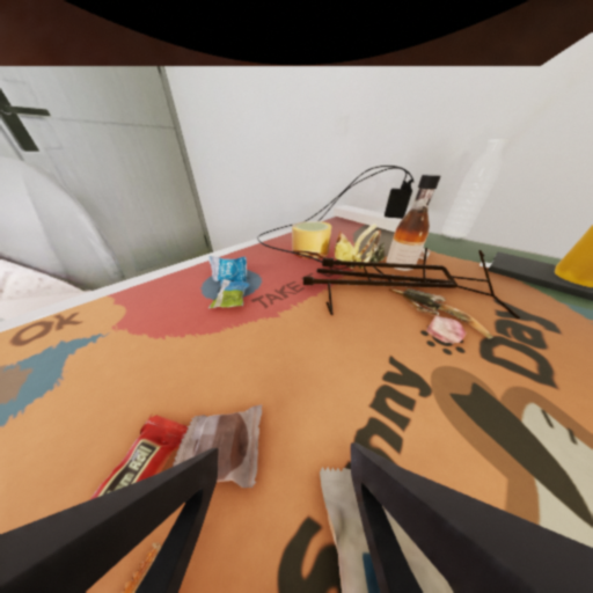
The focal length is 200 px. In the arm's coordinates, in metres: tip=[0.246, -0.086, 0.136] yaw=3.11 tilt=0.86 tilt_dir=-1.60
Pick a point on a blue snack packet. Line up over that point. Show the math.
Blue snack packet: pixel (238, 265)
Spot straight below the gripper: (286, 487)
Offset right in the image ≈ -0.086 m
Offset up in the image ≈ 0.248 m
Image right, in the arm's axes = (cos(yaw), sin(yaw)) = (cos(3.11), sin(3.11)) = (-1.000, 0.032)
Image up, in the arm's axes = (-sin(yaw), cos(yaw)) = (-0.032, -1.000)
Move = offset right · image right + offset up · image up = -0.086 · (-1.000, 0.032) + 0.248 · (-0.032, -1.000) = (0.078, -0.251) m
New position = tip + move = (0.246, -0.086) + (0.078, -0.251) = (0.324, -0.337) m
Length of the move = √(0.078² + (-0.251)²) = 0.263 m
Lined up already (within 0.02 m)? 0.263 ≥ 0.02, so no
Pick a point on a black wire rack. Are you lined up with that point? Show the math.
Black wire rack: pixel (422, 282)
Spot straight below the gripper: (286, 487)
Offset right in the image ≈ 0.196 m
Offset up in the image ≈ 0.224 m
Image right, in the arm's axes = (cos(yaw), sin(yaw)) = (cos(3.11), sin(3.11)) = (-1.000, 0.032)
Image up, in the arm's axes = (-sin(yaw), cos(yaw)) = (-0.032, -1.000)
Move = offset right · image right + offset up · image up = 0.196 · (-1.000, 0.032) + 0.224 · (-0.032, -1.000) = (-0.203, -0.218) m
New position = tip + move = (0.246, -0.086) + (-0.203, -0.218) = (0.043, -0.304) m
Length of the move = √((-0.203)² + (-0.218)²) = 0.298 m
Lined up (within 0.02 m)? 0.298 ≥ 0.02, so no
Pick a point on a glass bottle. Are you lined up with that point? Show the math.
Glass bottle: pixel (418, 226)
Spot straight below the gripper: (286, 487)
Offset right in the image ≈ 0.191 m
Offset up in the image ≈ 0.276 m
Image right, in the arm's axes = (cos(yaw), sin(yaw)) = (cos(3.11), sin(3.11)) = (-1.000, 0.032)
Image up, in the arm's axes = (-sin(yaw), cos(yaw)) = (-0.032, -1.000)
Move = offset right · image right + offset up · image up = 0.191 · (-1.000, 0.032) + 0.276 · (-0.032, -1.000) = (-0.200, -0.270) m
New position = tip + move = (0.246, -0.086) + (-0.200, -0.270) = (0.046, -0.356) m
Length of the move = √((-0.200)² + (-0.270)²) = 0.336 m
Lined up (within 0.02 m)? 0.336 ≥ 0.02, so no
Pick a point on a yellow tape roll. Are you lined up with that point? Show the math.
Yellow tape roll: pixel (313, 232)
Spot straight below the gripper: (286, 487)
Offset right in the image ≈ 0.035 m
Offset up in the image ≈ 0.319 m
Image right, in the arm's axes = (cos(yaw), sin(yaw)) = (cos(3.11), sin(3.11)) = (-1.000, 0.032)
Image up, in the arm's axes = (-sin(yaw), cos(yaw)) = (-0.032, -1.000)
Move = offset right · image right + offset up · image up = 0.035 · (-1.000, 0.032) + 0.319 · (-0.032, -1.000) = (-0.045, -0.318) m
New position = tip + move = (0.246, -0.086) + (-0.045, -0.318) = (0.201, -0.404) m
Length of the move = √((-0.045)² + (-0.318)²) = 0.321 m
Lined up (within 0.02 m)? 0.321 ≥ 0.02, so no
